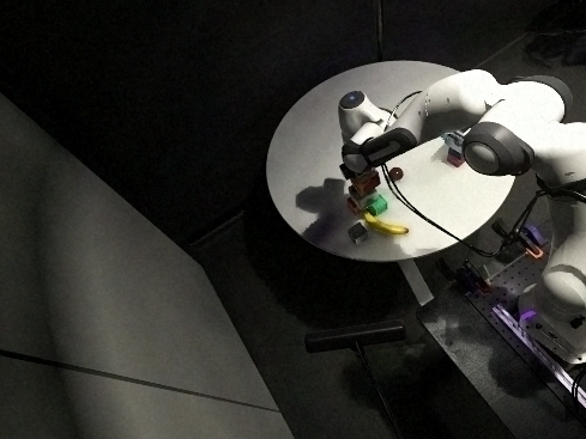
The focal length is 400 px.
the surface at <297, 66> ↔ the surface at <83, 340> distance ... 1.6 metres
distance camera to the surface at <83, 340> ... 0.8 metres
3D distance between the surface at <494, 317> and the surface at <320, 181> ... 0.8 metres
